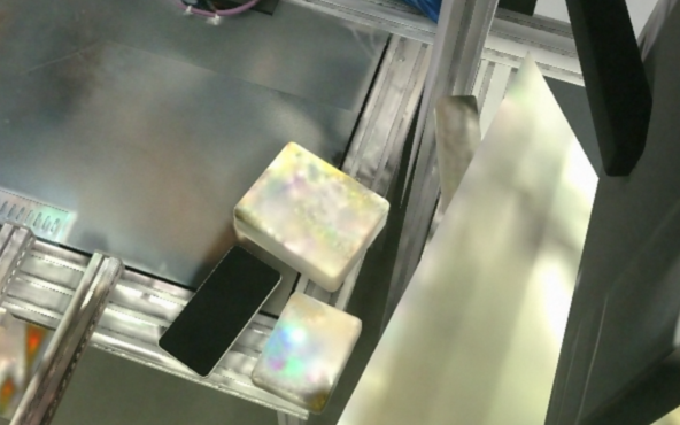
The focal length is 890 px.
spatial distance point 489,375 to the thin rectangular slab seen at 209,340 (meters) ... 0.454
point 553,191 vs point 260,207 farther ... point 260,207
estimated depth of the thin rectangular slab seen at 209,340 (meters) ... 0.966
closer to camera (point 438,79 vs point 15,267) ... point 438,79
